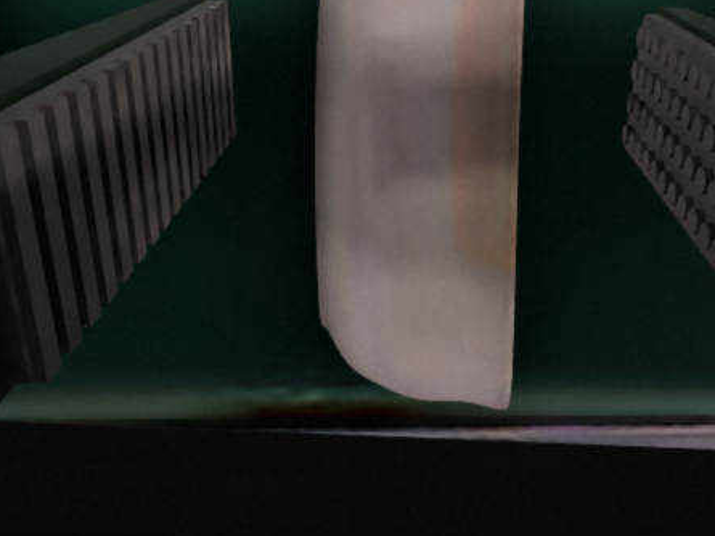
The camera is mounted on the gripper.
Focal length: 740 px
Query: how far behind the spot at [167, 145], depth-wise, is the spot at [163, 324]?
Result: The gap is 3.4 inches.
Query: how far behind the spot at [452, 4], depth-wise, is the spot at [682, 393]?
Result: The gap is 1.7 inches.
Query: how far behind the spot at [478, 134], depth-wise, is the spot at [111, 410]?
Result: The gap is 2.0 inches.
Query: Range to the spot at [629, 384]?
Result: About 6.6 inches from the camera.
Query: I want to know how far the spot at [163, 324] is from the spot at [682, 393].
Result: The distance is about 4.8 inches.
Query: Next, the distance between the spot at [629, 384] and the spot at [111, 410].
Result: 4.7 inches
